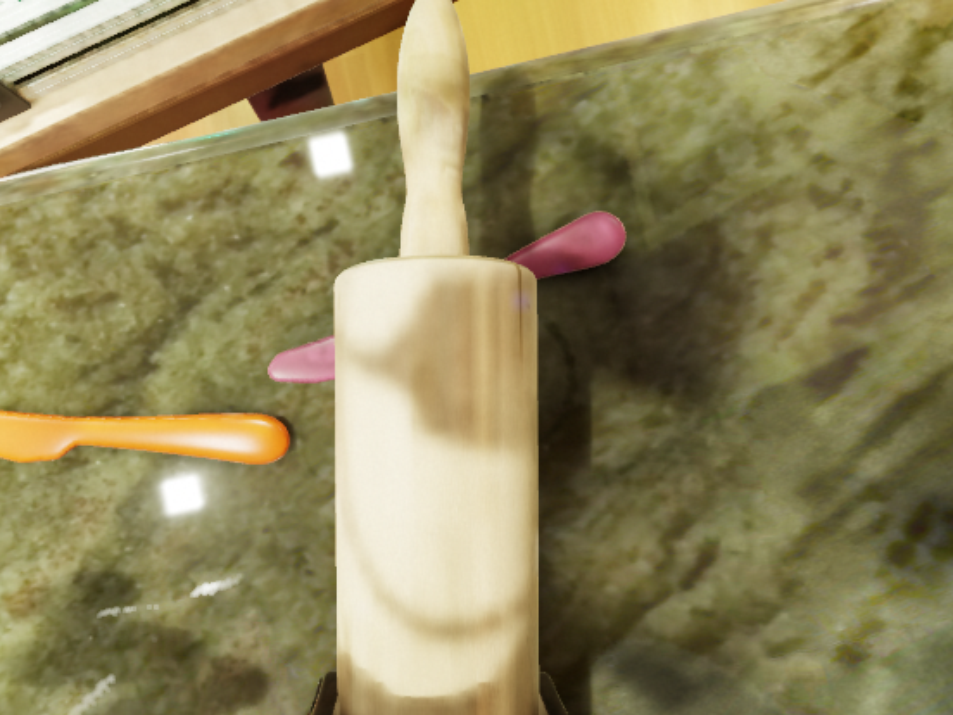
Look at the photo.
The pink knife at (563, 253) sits 17.8 cm from the gripper's fingertips.
